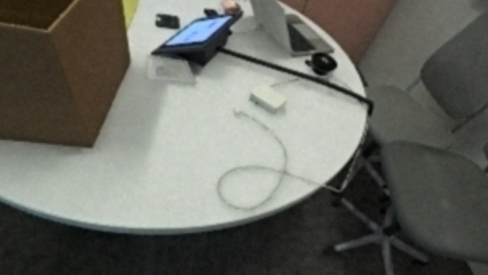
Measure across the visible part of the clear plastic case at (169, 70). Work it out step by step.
Actual size ≈ 13.4 cm
Edge pixels: (146, 68), (192, 73)
Size in pixels = √((192 − 146)² + (73 − 68)²) = 46 px
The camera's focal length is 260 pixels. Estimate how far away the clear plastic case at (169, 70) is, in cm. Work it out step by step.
Distance from the camera = focal length × actual size ÷ size in pixels = 260 × 13.4 ÷ 46 = 75.7 cm
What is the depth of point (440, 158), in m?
1.086
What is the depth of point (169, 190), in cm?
55.9
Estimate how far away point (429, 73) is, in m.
1.430
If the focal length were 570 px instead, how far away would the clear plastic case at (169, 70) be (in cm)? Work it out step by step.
Distance from the camera = focal length × actual size ÷ size in pixels = 570 × 13.4 ÷ 46 = 166.0 cm
